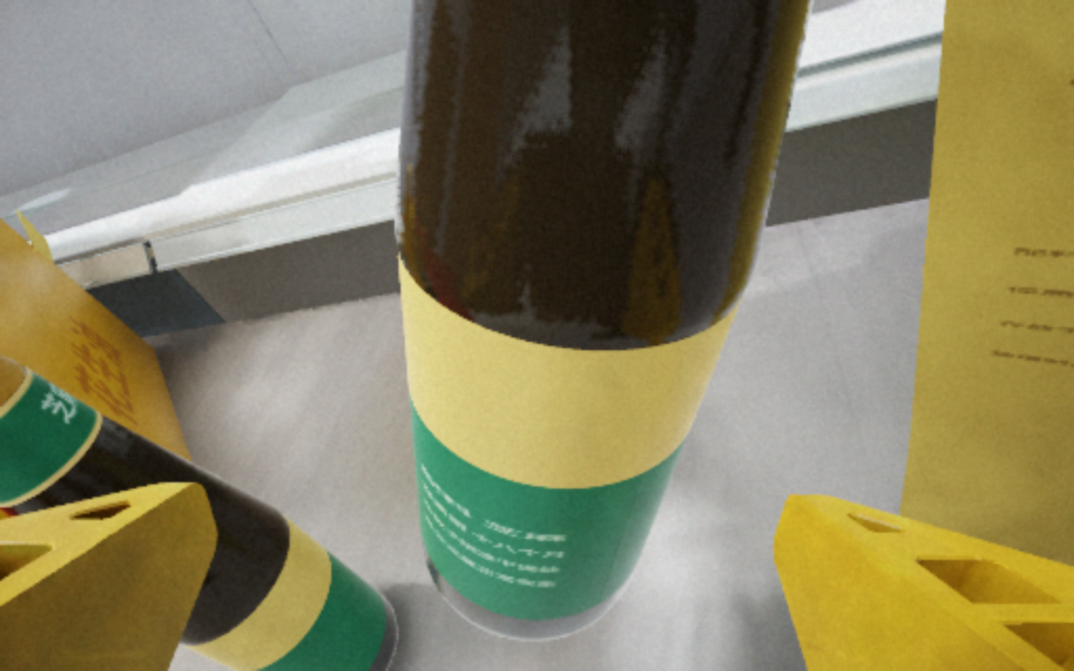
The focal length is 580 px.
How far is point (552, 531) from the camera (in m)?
0.111
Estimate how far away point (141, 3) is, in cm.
76.3
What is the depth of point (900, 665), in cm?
6.8
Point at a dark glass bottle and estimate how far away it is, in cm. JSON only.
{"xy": [521, 273], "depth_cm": 7.5}
